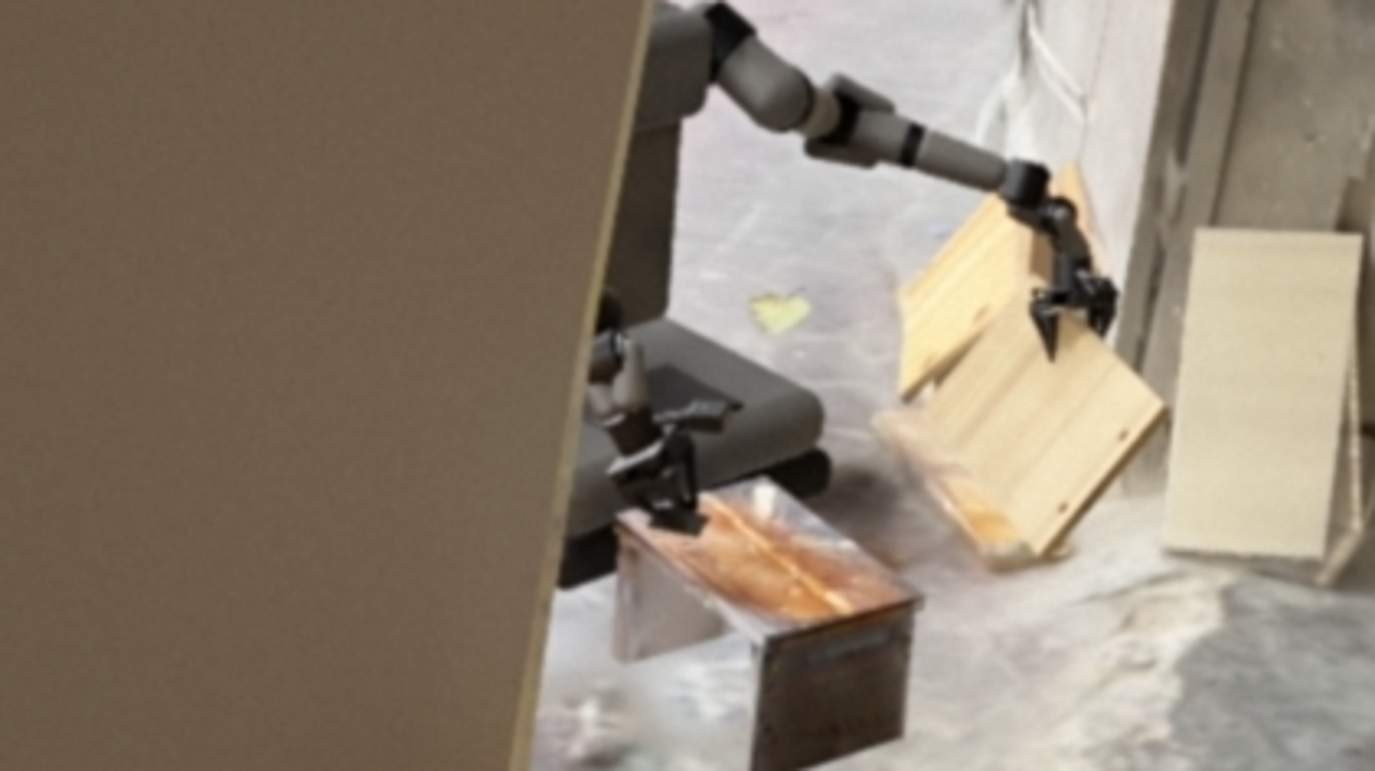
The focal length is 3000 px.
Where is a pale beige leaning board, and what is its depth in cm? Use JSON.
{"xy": [1249, 426], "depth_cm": 388.5}
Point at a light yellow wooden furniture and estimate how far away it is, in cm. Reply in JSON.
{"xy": [1010, 387], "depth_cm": 417.9}
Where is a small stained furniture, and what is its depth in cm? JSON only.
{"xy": [860, 625], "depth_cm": 345.1}
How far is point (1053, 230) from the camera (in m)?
4.057
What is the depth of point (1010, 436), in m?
4.126
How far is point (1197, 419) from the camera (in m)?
3.910
